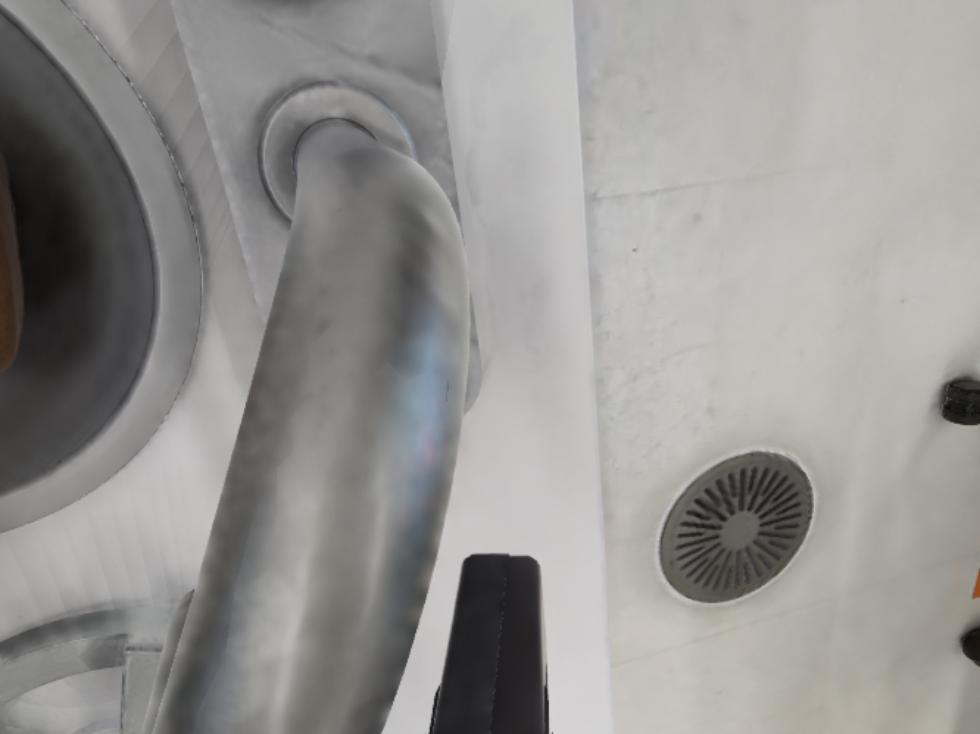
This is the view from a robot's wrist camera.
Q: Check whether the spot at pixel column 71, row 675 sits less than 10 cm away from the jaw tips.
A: no
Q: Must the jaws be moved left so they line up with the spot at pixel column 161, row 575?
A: yes
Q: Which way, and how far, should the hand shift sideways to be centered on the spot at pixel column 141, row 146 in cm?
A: Centering the tool tip on the spot at pixel column 141, row 146 calls for a sideways translation of 9.3 cm to the left.
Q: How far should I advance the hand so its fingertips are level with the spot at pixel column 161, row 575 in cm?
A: The axial distance from the jaws to the spot at pixel column 161, row 575 is 8.4 cm.
